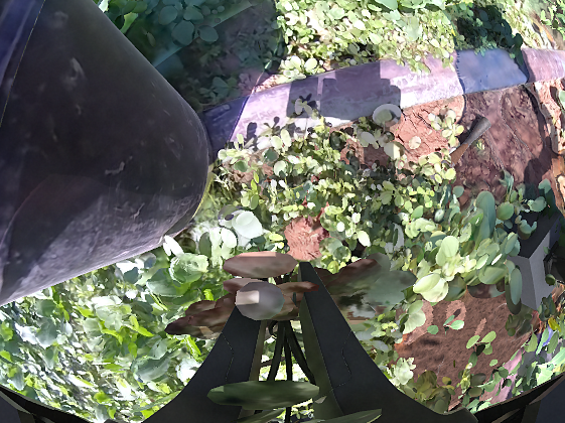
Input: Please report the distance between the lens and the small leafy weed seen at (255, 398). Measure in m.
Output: 0.043m
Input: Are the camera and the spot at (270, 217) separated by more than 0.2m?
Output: yes
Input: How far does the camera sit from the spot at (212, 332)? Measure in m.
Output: 0.098m
